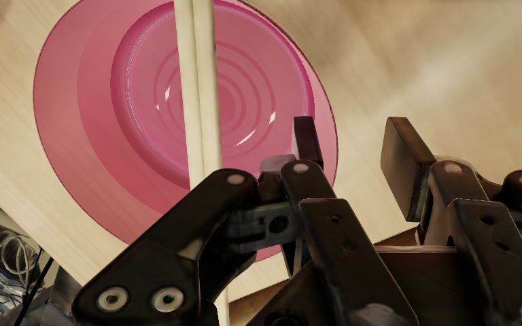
How much approach distance remains between the fingertips and the spot at 514,83?
(1) 1.8 centimetres
(2) 2.9 centimetres
=> 1
How far must the end effector move forward until its tips are level with the spot at 19,100?
(1) 12.9 centimetres
(2) 6.8 centimetres
=> 2
left or right of the gripper, the spot at 397,33?
(1) right
(2) left
=> 1
is the spot at 19,100 on the gripper's right side
(1) No
(2) Yes
=> 1
In the tool frame, what's the up-or-down component of the offset to the spot at 397,33 from the tool axis?
(1) down 3.3 centimetres
(2) up 3.3 centimetres
=> 2
Which way is the spot at 514,83 from the gripper, left or right?
(1) right
(2) left
=> 1
Would the jaws have to travel up or down in the wrist-cam image to be aimed directly at the spot at 514,83?
(1) up
(2) down
=> 1
how far in front of the tool tip is the spot at 397,33, along the approach
(1) 4.1 centimetres
(2) 2.8 centimetres
(3) 8.4 centimetres
(4) 5.8 centimetres
=> 2
